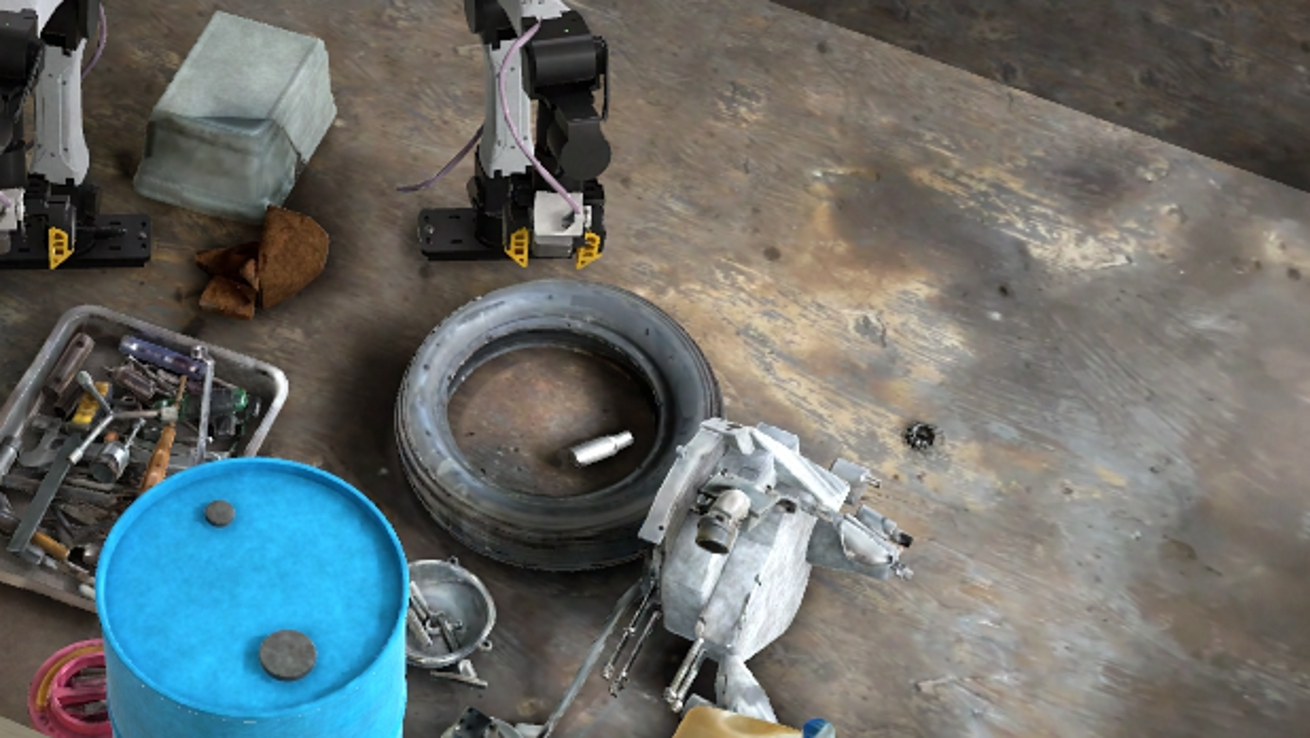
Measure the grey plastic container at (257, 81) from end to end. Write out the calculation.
Actual size ≈ 24.8 cm
Opposite edges: (214, 215), (267, 25)
Size in the image = sqrt((267 - 214)^2 + (215 - 25)^2) = 197 px
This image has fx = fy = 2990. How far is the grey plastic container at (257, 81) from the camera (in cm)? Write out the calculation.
Depth = focal length * actual size / size in the image = 2990 * 24.8 / 197 = 376.4 cm
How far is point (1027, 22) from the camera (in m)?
4.015
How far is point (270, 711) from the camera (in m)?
2.686
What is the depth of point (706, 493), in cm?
319.9
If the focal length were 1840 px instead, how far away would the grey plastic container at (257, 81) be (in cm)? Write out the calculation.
Depth = focal length * actual size / size in the image = 1840 * 24.8 / 197 = 231.6 cm
